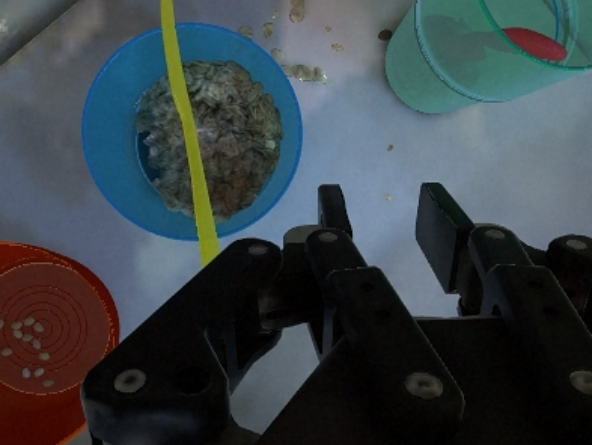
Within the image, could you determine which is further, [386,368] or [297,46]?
[297,46]

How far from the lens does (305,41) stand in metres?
0.321

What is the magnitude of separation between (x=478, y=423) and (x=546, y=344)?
19 millimetres

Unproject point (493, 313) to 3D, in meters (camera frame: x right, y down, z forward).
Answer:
(0.043, 0.019, 0.106)

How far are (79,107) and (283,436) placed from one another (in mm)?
290

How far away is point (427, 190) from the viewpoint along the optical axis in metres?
0.161

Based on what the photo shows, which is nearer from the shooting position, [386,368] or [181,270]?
[386,368]

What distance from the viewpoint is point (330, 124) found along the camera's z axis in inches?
12.73

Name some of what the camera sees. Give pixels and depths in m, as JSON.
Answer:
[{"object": "blue bowl", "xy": [127, 195], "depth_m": 0.288}, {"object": "oats", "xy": [262, 106], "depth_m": 0.297}, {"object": "red spoon", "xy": [549, 50], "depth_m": 0.180}]

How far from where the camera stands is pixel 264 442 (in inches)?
2.90

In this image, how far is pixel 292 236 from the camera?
13.9 centimetres

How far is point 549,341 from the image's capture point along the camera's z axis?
8.4 cm

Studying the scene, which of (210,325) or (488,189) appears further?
(488,189)

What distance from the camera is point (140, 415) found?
77 mm

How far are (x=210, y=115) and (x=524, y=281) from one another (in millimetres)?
241

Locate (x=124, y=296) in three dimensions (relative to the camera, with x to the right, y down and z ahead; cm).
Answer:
(-10.9, 4.7, 31.4)

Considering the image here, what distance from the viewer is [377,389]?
7.8 centimetres

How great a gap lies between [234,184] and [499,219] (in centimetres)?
18.4
